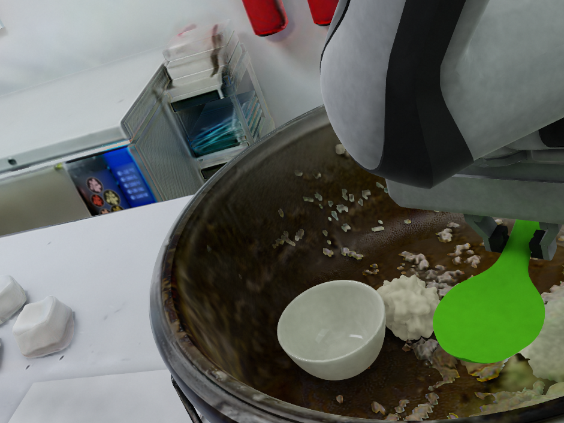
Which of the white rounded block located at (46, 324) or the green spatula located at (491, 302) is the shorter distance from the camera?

the green spatula

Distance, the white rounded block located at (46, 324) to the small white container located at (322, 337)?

409 millimeters

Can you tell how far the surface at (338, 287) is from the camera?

627 millimeters

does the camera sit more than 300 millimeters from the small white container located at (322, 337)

yes

